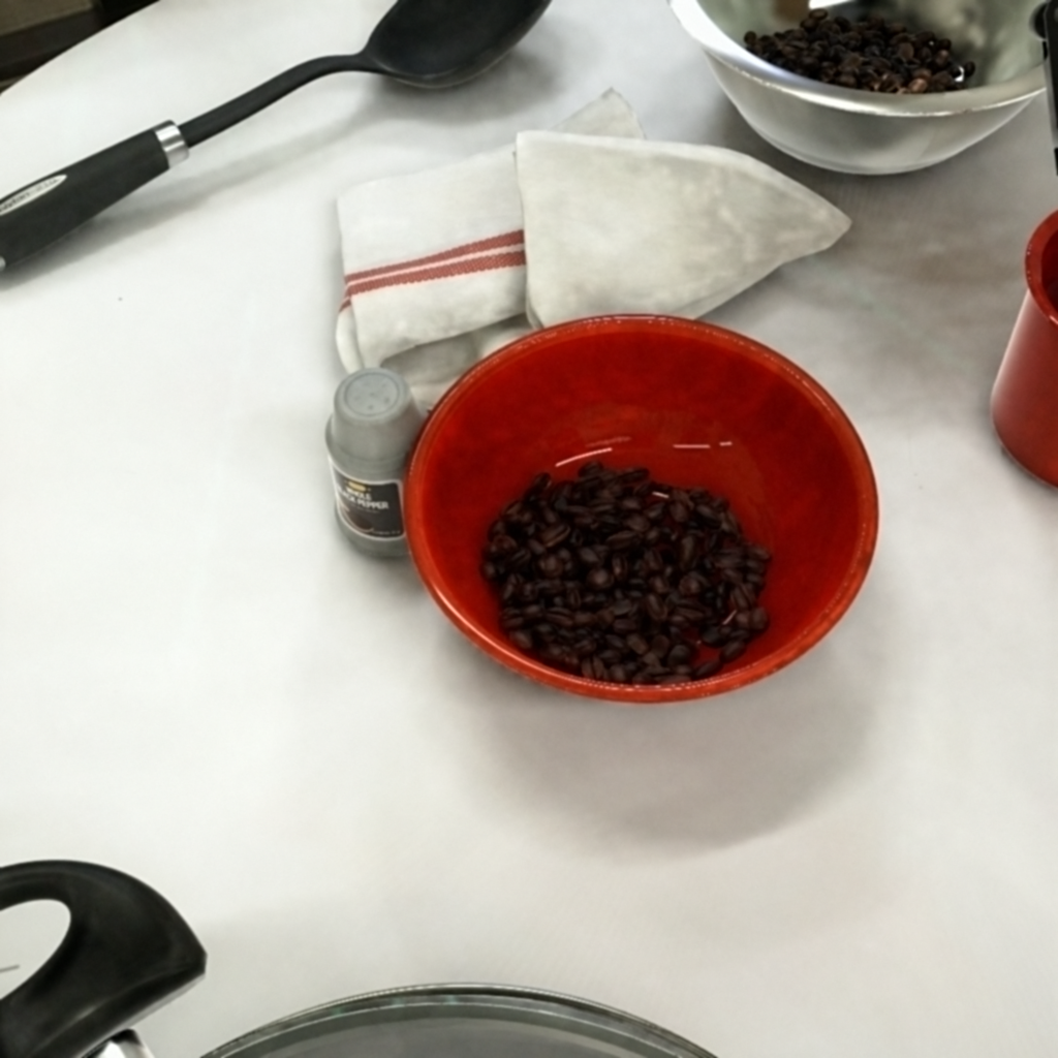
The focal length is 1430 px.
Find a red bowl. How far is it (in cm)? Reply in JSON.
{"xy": [631, 389], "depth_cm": 55.2}
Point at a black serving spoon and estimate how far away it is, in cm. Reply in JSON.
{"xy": [418, 26], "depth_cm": 70.9}
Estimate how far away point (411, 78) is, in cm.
67.2
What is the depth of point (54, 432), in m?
0.584
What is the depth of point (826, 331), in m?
0.606
